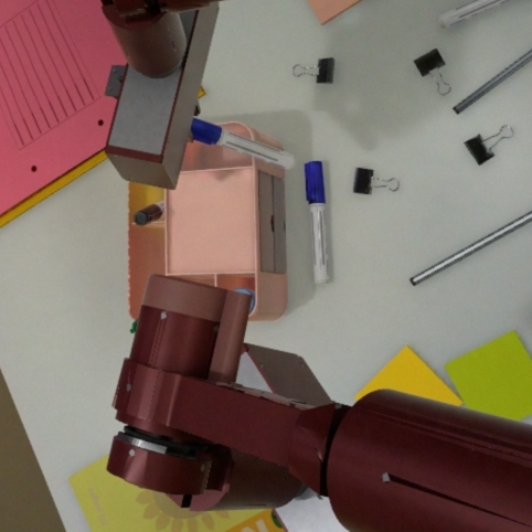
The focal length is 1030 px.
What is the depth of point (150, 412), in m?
0.497
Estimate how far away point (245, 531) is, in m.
1.058
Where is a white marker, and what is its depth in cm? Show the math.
Pixel: (317, 223)
Edge pixels: (317, 203), (321, 283)
Size in the image = sqrt((321 - 317)**2 + (283 - 203)**2) = 80 px
Real size ~ 8.2 cm
Distance = focal length * real size / size in the image = 1030 * 8.2 / 80 = 105.6 cm
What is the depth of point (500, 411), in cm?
97.4
